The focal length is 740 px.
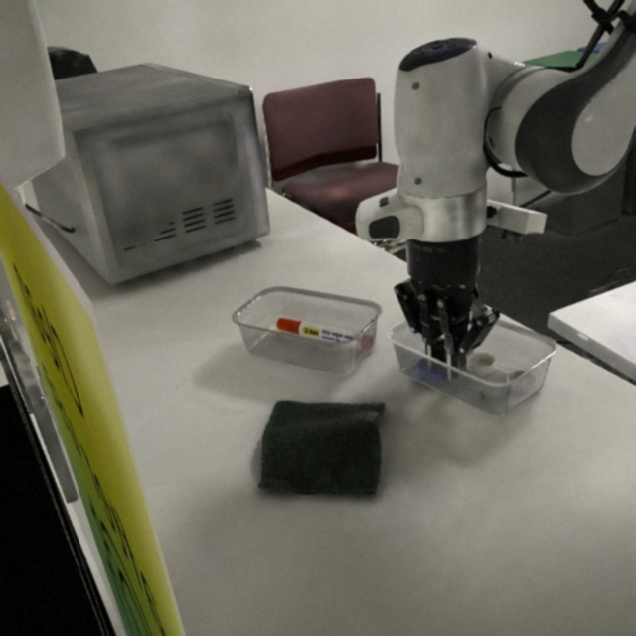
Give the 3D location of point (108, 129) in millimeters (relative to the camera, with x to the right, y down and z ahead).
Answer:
(-292, -263, 1032)

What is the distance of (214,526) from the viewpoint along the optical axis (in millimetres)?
675

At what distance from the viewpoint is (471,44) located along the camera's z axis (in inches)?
25.93

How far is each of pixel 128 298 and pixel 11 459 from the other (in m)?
1.419

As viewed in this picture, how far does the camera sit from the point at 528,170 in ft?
2.164

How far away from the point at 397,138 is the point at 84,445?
54.8 cm

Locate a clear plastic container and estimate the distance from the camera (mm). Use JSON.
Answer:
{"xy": [499, 394], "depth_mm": 746}

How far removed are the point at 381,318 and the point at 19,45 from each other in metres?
0.531

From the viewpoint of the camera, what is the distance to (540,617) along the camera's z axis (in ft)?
1.825

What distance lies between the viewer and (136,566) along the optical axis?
0.617 ft

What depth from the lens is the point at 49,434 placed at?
0.446 m

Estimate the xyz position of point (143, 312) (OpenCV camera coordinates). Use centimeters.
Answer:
(-25.2, -0.8, 106.9)

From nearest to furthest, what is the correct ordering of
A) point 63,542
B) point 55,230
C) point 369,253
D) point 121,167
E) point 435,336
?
1. point 435,336
2. point 121,167
3. point 369,253
4. point 55,230
5. point 63,542

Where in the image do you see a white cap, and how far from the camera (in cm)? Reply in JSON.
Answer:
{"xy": [475, 363], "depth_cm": 86.0}

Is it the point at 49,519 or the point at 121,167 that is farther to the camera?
the point at 49,519

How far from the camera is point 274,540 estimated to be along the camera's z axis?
0.653 m

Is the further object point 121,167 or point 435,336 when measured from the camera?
point 121,167

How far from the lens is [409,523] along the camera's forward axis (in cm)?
65.4

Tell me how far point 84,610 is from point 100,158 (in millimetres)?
1177
